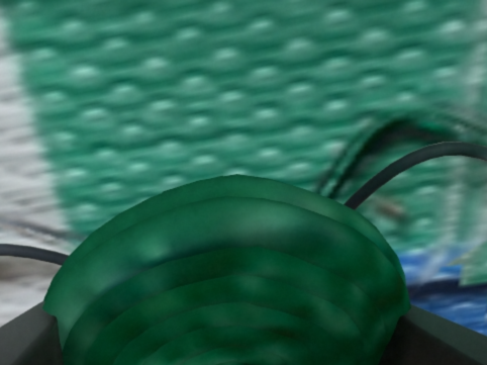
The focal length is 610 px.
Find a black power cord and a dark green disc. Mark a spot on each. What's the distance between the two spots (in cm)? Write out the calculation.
Black power cord: at (392, 172), depth ~ 14.8 cm
Dark green disc: at (273, 350), depth ~ 9.8 cm
Gap across the image ~ 5.1 cm
Depth gap = 14.8 - 9.8 = 5.0 cm
Distance = sqrt(gap across the image**2 + depth gap**2) = sqrt(5.1**2 + 5.0**2) = 7.1 cm
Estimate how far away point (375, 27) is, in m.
0.138
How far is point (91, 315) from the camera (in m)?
0.097
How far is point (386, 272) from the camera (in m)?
0.094
